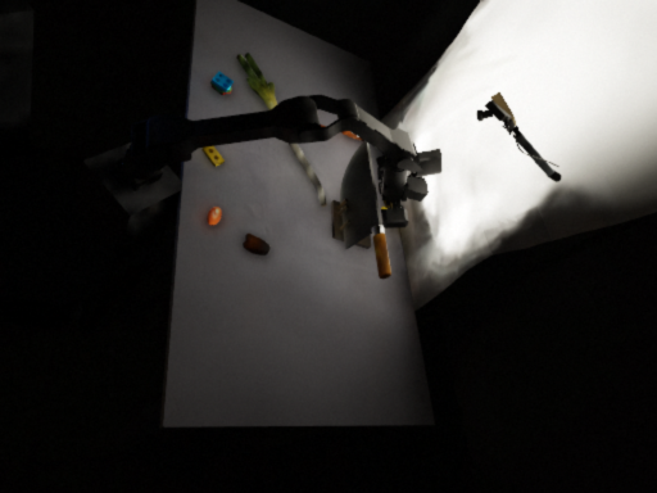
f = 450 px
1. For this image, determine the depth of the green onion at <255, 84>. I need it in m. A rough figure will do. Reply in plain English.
Roughly 1.19 m.
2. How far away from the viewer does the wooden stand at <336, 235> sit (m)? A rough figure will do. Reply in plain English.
About 1.10 m from the camera.
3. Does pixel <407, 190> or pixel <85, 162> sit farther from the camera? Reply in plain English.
Pixel <407, 190>, I'd say.
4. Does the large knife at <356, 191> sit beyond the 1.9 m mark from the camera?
no
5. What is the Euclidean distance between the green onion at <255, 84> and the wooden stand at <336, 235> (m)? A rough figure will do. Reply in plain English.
approx 0.47 m
